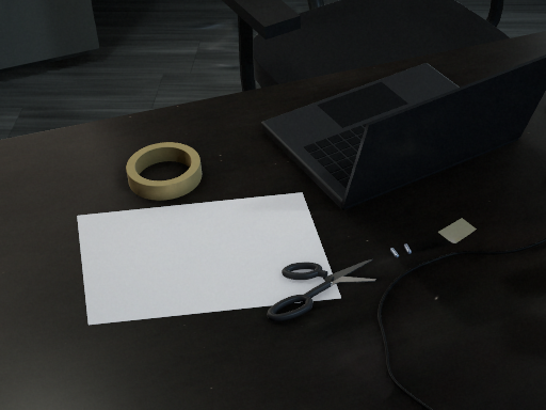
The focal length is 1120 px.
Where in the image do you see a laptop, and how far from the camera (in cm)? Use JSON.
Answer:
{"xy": [371, 141], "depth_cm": 127.7}

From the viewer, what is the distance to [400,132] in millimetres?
1297

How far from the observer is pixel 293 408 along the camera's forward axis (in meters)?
1.180

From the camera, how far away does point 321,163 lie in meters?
1.490

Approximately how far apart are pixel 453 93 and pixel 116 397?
1.666ft

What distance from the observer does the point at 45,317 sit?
1313 mm

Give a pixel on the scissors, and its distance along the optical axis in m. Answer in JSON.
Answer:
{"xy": [323, 273], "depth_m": 1.332}

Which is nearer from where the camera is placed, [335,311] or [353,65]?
[335,311]

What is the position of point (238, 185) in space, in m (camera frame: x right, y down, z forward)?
(-0.046, -0.026, 1.492)

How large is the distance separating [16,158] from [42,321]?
0.345m

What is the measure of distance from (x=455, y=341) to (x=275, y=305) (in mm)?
209

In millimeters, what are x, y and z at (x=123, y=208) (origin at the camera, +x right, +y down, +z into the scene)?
(-197, 5, 1468)

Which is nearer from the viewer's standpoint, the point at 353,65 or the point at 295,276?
the point at 295,276

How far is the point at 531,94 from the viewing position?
4.606 feet

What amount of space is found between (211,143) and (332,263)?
30.9 cm

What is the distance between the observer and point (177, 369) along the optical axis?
1.234 metres

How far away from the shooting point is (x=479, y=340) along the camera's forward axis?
124.2 centimetres

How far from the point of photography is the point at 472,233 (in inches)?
54.55

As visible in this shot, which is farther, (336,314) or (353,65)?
(353,65)
